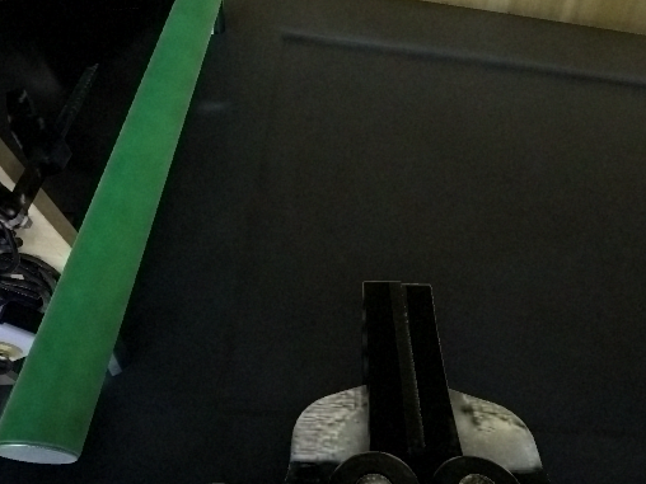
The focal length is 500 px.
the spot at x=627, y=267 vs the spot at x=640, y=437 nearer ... the spot at x=640, y=437
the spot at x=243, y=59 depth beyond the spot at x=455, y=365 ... 7 cm
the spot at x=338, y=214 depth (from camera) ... 16 cm
